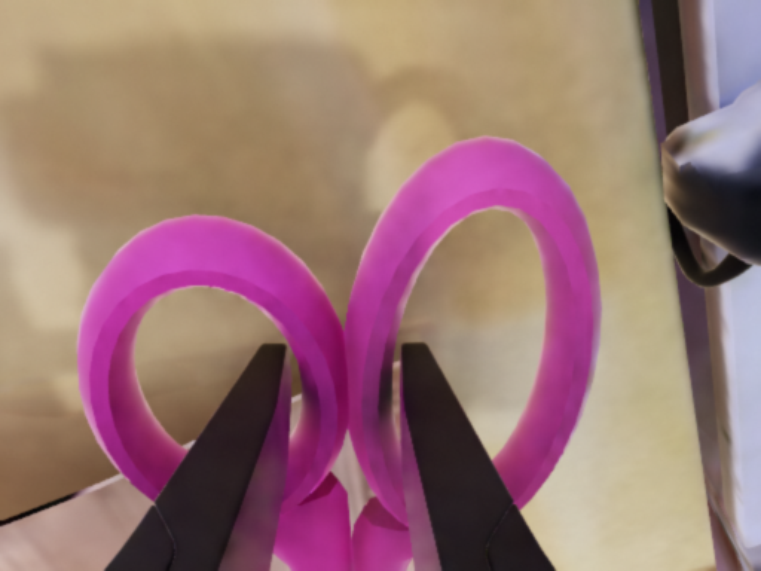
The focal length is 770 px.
Q: Right or left: which way to slide the gripper toward pixel (124, 521)?
A: Looks like left.
Q: Right or left: which way to slide the gripper toward pixel (67, 516)?
A: Looks like left.
Q: Right or left: which way to slide the gripper toward pixel (112, 498)?
A: Looks like left.
Q: What is the projected distance from the fingertips to pixel (124, 521) along the approach direction?
A: About 12 mm, forward only.
Q: Please tell me the depth of pixel (112, 498) as seen from the camera.
A: It's roughly 179 mm from the lens.
